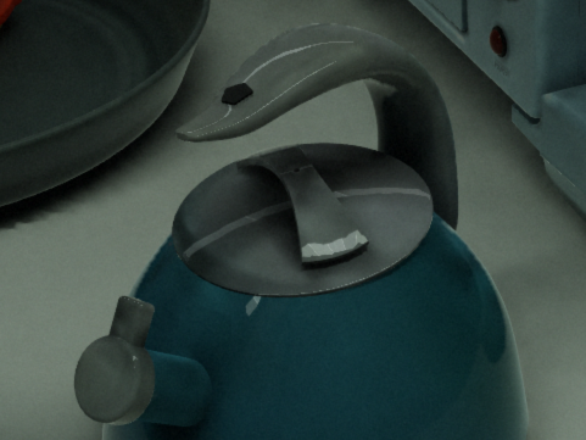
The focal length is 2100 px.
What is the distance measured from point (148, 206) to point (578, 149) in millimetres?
155

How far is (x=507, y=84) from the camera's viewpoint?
29.13 inches

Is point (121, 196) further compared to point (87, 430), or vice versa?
point (121, 196)

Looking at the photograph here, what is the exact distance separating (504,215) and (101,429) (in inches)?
6.85

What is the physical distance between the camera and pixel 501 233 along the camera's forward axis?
719mm

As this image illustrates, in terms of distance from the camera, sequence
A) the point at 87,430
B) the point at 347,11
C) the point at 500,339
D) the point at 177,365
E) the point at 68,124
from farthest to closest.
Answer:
the point at 347,11
the point at 68,124
the point at 87,430
the point at 500,339
the point at 177,365

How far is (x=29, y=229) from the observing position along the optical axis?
29.04 inches

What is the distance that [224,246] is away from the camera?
578 mm

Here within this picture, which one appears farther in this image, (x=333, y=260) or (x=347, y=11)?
(x=347, y=11)

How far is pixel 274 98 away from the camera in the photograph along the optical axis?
1.801 feet

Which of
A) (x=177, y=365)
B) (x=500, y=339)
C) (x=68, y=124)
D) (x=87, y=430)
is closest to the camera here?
(x=177, y=365)

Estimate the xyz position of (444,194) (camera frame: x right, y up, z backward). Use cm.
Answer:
(4.5, 0.8, -62.0)

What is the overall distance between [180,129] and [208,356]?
2.60 inches

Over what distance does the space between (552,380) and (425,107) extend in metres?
0.101

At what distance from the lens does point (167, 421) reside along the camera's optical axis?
1.831ft

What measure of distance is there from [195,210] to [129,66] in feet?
0.792

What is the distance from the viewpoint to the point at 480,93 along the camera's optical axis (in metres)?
0.807

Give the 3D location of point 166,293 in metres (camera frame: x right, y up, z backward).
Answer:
(-0.035, -0.020, -0.582)

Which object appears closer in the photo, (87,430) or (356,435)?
(356,435)

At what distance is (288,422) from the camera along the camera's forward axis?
55.9cm

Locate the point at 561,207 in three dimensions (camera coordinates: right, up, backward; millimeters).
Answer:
(94, 4, -732)

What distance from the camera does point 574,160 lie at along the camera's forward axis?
706 mm

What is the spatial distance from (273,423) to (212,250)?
0.052 metres
